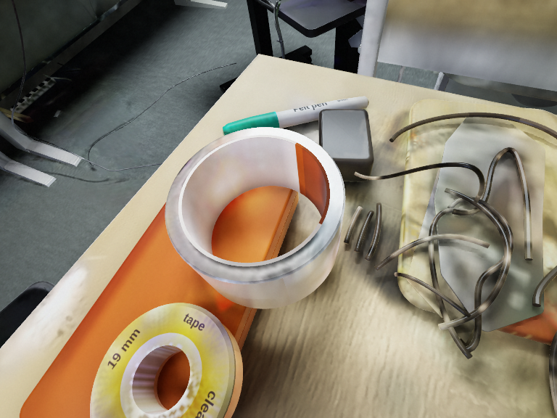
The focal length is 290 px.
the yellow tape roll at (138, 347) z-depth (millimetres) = 140
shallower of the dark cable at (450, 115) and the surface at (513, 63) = dark cable at (450, 115)
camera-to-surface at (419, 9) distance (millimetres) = 307
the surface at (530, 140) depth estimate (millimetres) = 229
